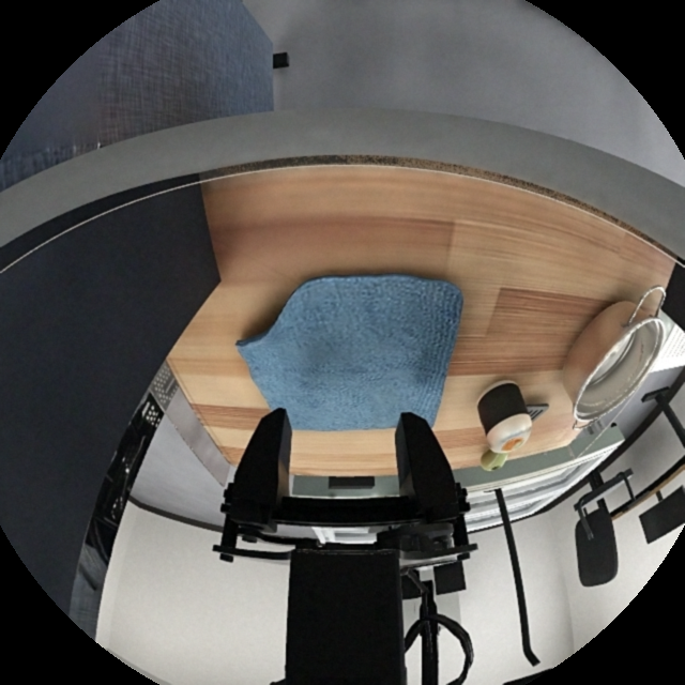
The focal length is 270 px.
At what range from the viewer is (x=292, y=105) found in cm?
39.8

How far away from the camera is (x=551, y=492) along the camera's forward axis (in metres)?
0.418

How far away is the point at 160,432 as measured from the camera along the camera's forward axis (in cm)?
119.9

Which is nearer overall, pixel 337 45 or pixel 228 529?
pixel 228 529

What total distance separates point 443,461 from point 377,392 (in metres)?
0.062

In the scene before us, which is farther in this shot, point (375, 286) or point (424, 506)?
point (375, 286)

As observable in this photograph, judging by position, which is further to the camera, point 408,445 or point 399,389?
point 399,389

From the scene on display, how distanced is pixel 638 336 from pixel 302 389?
0.258 meters

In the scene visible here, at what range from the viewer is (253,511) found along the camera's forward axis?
7.9 centimetres

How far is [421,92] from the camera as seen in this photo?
37.0cm

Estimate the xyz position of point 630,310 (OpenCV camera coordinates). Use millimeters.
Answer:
(179, -20, 95)

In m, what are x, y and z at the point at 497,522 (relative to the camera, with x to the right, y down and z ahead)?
(0.429, 0.501, 0.536)

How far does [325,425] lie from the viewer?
0.558 feet

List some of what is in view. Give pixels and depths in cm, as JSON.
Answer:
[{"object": "blue cloth", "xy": [343, 341], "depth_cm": 12.7}, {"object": "silver metal pot", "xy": [592, 393], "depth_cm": 15.0}]

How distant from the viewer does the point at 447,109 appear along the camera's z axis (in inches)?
15.31

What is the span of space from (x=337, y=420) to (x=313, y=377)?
1.62 inches

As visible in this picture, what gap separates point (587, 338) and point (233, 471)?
1.725 meters

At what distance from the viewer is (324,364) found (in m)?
0.136
